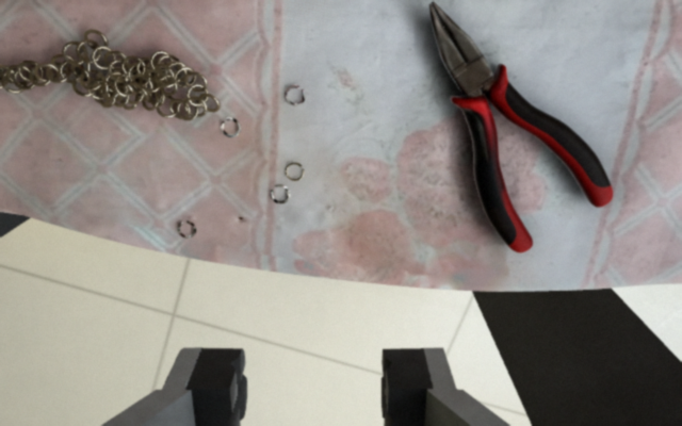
The surface at (600,410) — depth?
(A) 468 millimeters
(B) 742 millimeters
Answer: (A) 468 millimeters
How far does the camera sit from the surface at (619,331)?
(A) 515 millimeters
(B) 303 millimeters
Answer: (A) 515 millimeters
Please tell me the depth of the surface at (612,318) as seen from the camera.
(A) 533 millimeters
(B) 340 millimeters
Answer: (A) 533 millimeters
Give me the range from the camera to the surface at (431,364).
(A) 252 millimeters
(B) 121 millimeters
Answer: (B) 121 millimeters
hey which is further back, the jump ring chain @ (166,72) or the surface at (648,353)
(A) the jump ring chain @ (166,72)
(B) the surface at (648,353)
Answer: (B) the surface at (648,353)
